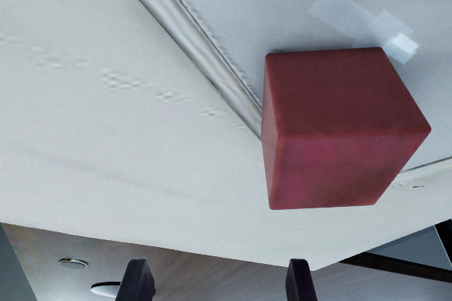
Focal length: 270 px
**Question:** Advance the TCP 0.1 meters along its approach direction: would it remain short of point (152, 267)?
**Answer:** yes

**Question:** Determine the left-right offset of the red cube from the fingertips.
**Answer:** Something like 0.051 meters to the right.

**Question:** The red cube: how far in front of the fingers, along the direction the hand points?
**Answer:** Something like 0.005 meters.

**Question:** Would point (356, 15) remain out ahead of the end effector after it moves 0.1 meters forward?
**Answer:** no

**Question:** Before grasping point (152, 267), does the gripper need to go left?
**Answer:** yes

**Question:** How far must I translate sideways so my jaws align with point (356, 15)?
**Answer:** It comes to 0.054 meters to the right.

